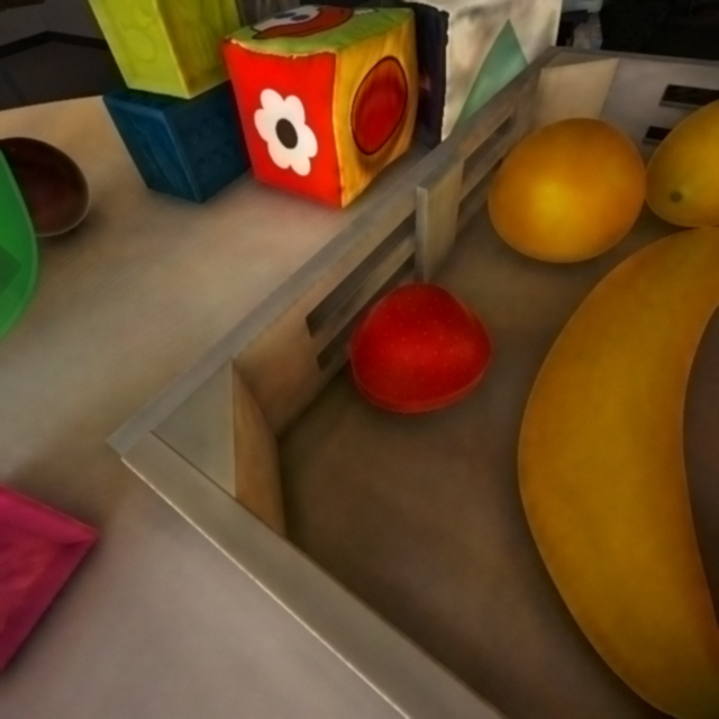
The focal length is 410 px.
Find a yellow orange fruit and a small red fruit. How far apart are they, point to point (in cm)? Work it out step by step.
Yellow orange fruit: pixel (560, 212), depth ~ 15.9 cm
Small red fruit: pixel (397, 357), depth ~ 12.0 cm
Offset in the image plane ~ 8.8 cm
Depth offset = 15.9 - 12.0 = 3.9 cm
Total distance = sqrt(offset in the image plane**2 + depth offset**2) = sqrt(8.8**2 + 3.9**2) = 9.6 cm
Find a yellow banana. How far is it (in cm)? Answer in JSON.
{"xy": [621, 407], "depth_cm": 10.3}
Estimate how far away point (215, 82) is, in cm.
23.3
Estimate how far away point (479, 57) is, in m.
0.23
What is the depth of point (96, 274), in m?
0.23
